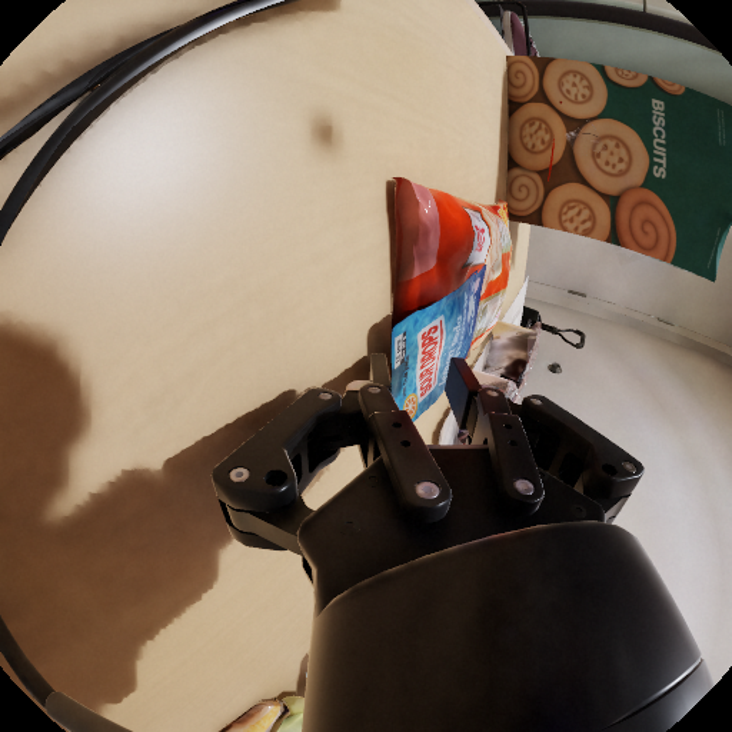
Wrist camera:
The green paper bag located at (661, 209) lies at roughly 209 millimeters from the camera.
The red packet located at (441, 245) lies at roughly 157 millimeters from the camera.
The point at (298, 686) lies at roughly 261 millimeters from the camera.
